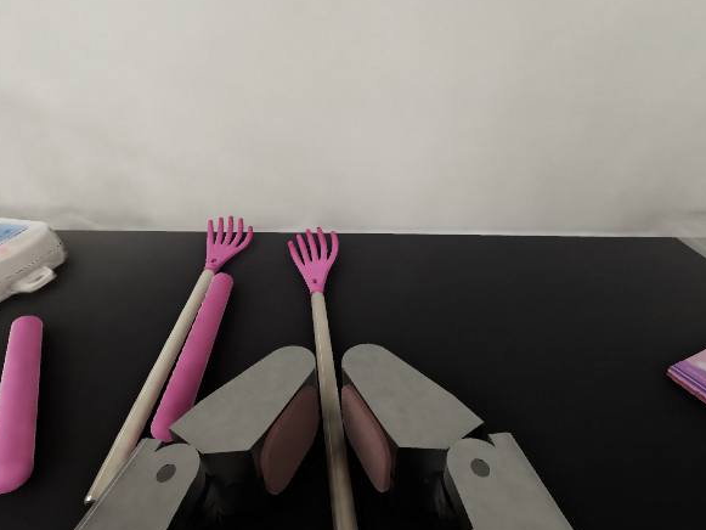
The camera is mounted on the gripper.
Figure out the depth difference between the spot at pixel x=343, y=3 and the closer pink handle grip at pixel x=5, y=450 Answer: 9.1 centimetres.
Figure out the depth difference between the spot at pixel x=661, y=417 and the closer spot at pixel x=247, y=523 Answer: 3.0 centimetres.
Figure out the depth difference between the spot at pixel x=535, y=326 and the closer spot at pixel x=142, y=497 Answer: 10.6 centimetres.
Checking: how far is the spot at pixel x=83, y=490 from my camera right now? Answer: 12.3 centimetres.
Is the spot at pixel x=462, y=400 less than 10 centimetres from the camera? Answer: No.
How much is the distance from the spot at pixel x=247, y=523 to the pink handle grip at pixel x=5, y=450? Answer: 10.0 centimetres.
